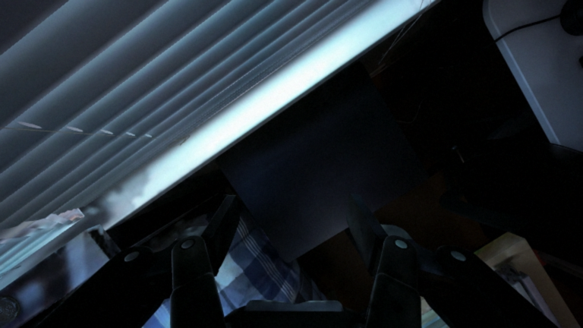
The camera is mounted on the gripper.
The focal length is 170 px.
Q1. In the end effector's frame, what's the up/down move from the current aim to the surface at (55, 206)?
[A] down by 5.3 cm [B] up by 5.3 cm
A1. A

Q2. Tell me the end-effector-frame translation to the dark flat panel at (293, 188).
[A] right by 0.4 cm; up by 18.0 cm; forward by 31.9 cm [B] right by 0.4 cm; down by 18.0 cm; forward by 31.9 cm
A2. B

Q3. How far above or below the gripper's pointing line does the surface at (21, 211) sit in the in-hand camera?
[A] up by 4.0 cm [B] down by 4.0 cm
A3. B

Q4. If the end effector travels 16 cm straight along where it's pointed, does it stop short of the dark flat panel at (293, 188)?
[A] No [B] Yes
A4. B

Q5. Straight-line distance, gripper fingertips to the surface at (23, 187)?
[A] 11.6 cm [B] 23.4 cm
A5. B

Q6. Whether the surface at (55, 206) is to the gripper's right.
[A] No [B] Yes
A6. A

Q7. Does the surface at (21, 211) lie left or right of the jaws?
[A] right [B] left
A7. B

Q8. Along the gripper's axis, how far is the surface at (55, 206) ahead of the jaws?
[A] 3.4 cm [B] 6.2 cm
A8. B

